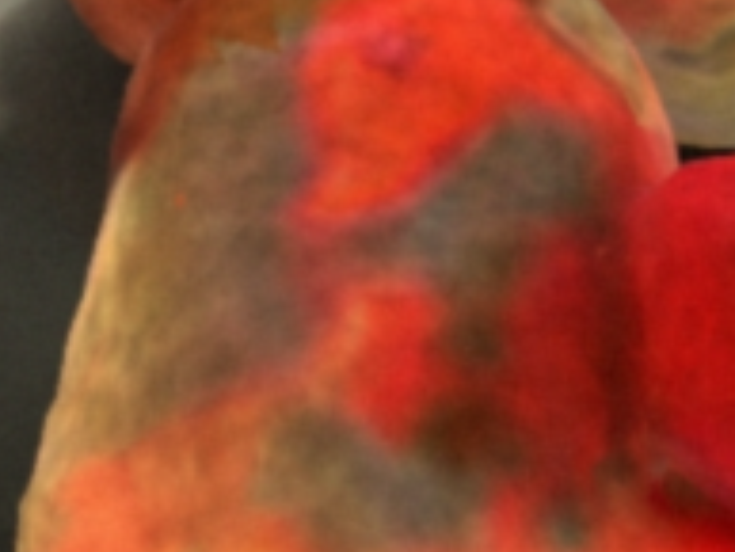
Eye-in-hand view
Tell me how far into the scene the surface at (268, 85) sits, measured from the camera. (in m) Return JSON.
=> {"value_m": 0.186}
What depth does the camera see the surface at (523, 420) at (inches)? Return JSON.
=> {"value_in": 6.7}
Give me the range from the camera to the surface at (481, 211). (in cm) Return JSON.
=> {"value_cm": 17.6}
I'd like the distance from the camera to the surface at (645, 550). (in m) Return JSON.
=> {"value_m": 0.178}
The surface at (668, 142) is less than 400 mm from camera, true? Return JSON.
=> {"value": true}
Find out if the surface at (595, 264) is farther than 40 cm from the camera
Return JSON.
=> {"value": false}
